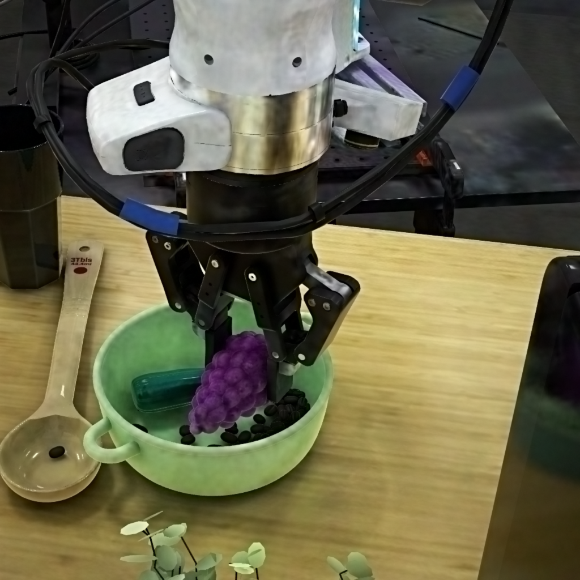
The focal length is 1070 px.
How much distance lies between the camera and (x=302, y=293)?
33.81 inches

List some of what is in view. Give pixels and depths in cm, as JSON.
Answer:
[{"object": "teal elongated toy", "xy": [145, 396], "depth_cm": 71.5}, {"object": "green plant", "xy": [166, 568], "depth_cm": 38.8}, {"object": "big spoon", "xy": [57, 427], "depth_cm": 70.4}]

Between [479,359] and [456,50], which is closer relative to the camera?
[479,359]

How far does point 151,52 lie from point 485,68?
1.307 feet

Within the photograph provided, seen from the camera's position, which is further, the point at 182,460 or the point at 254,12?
the point at 182,460

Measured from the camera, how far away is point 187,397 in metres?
0.723

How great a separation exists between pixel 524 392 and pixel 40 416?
1.219 ft

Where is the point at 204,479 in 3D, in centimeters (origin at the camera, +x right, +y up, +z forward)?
(-5.2, -11.6, 65.2)

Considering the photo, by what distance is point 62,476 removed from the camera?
0.684m

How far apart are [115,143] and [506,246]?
1.566 ft

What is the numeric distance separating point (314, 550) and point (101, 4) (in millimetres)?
953

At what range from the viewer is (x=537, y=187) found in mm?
1074

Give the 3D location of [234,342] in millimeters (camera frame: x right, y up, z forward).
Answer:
(-35, -34, 682)

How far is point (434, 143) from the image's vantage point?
3.453 ft

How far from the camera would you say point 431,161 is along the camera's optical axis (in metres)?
1.064

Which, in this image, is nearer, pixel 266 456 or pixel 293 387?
pixel 266 456

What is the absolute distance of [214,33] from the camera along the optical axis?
0.515 meters

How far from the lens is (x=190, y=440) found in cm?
70.8
